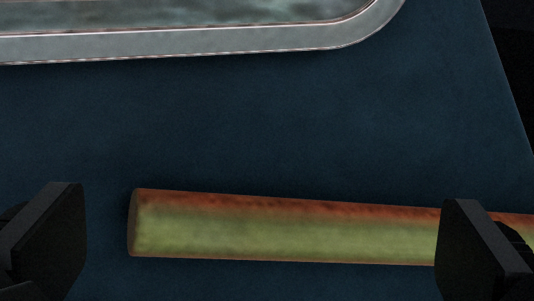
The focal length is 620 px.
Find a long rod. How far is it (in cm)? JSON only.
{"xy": [350, 233], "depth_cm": 25.3}
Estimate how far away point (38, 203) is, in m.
0.13
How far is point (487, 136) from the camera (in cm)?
29.2
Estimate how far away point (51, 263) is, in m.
0.13
